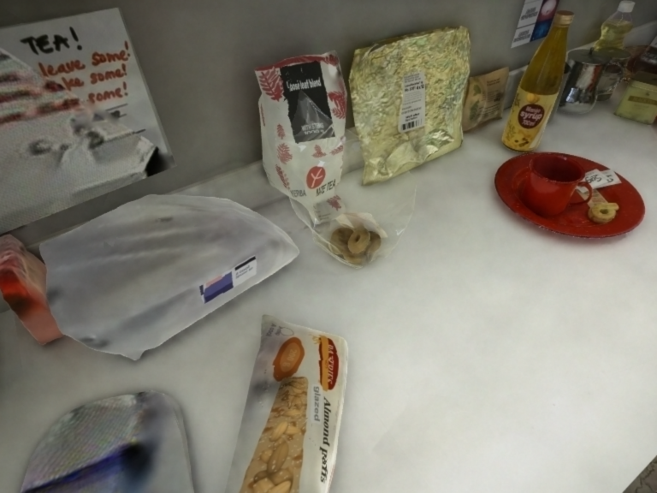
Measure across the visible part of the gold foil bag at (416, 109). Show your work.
Actual span ≈ 24.7 cm
Opposite edges: (406, 35), (424, 162)
Apparent span = √((424 - 406)² + (162 - 35)²) = 128 px
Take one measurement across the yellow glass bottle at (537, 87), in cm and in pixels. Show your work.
Actual span ≈ 7.7 cm
Opposite edges: (520, 81), (557, 95)
Apparent span = √((557 - 520)² + (95 - 81)²) = 40 px
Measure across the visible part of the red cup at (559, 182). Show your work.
Actual span ≈ 11.1 cm
Opposite edges: (551, 214), (567, 156)
Apparent span = √((567 - 551)² + (214 - 156)²) = 60 px
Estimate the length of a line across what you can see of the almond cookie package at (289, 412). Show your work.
Actual span ≈ 10.6 cm
Opposite edges: (245, 403), (340, 423)
Apparent span = √((340 - 245)² + (423 - 403)²) = 97 px
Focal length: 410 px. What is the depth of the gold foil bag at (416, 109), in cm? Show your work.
Distance = focal length · actual span / apparent span = 410 · 24.7 / 128 = 79.1 cm
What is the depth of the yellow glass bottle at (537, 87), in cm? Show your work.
Distance = focal length · actual span / apparent span = 410 · 7.7 / 40 = 78.9 cm
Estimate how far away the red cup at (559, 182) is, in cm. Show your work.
Distance = focal length · actual span / apparent span = 410 · 11.1 / 60 = 75.8 cm
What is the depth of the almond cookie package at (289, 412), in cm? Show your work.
Distance = focal length · actual span / apparent span = 410 · 10.6 / 97 = 44.8 cm
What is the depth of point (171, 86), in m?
0.581
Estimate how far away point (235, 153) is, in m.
0.706
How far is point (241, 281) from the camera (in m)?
0.593
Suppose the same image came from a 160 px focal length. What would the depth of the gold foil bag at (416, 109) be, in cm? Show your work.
Distance = focal length · actual span / apparent span = 160 · 24.7 / 128 = 30.9 cm
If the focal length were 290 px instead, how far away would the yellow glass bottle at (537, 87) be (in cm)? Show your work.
Distance = focal length · actual span / apparent span = 290 · 7.7 / 40 = 55.8 cm
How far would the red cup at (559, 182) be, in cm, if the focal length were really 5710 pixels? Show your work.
Distance = focal length · actual span / apparent span = 5710 · 11.1 / 60 = 1056.3 cm
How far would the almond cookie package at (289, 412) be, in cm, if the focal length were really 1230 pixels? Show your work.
Distance = focal length · actual span / apparent span = 1230 · 10.6 / 97 = 134.4 cm
